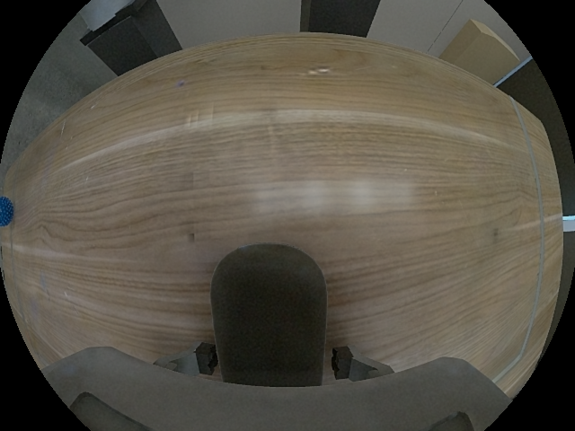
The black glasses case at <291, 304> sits 89mm from the camera.
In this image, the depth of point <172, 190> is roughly 130mm.
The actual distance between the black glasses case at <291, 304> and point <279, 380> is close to 50mm.
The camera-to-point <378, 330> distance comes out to 121mm.
